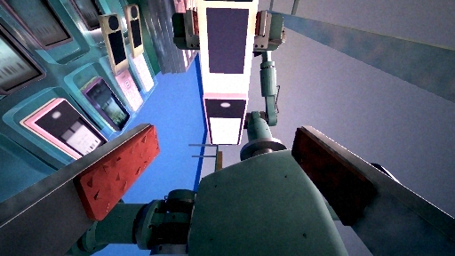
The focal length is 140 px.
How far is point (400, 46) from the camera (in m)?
0.419
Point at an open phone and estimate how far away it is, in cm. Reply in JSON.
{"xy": [115, 50], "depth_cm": 28.3}
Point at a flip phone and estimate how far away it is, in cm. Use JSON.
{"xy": [228, 79], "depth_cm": 15.6}
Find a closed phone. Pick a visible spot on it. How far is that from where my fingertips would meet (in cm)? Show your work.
Where the fingertips would meet: pixel (225, 140), depth ≈ 7.6 cm
Closed phone: pixel (108, 109), depth ≈ 28.8 cm
Forward = object depth - fingertip depth = 28.8 - 7.6 = 21.2 cm
Right of the fingertips ≈ -24.4 cm
Down from the fingertips ≈ -4.4 cm
Straight-line distance = √(forward² + right² + down²) = √(21.2² + (-24.4)² + (-4.4)²) = 32.6 cm
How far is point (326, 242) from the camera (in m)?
0.241
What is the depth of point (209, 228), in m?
0.310
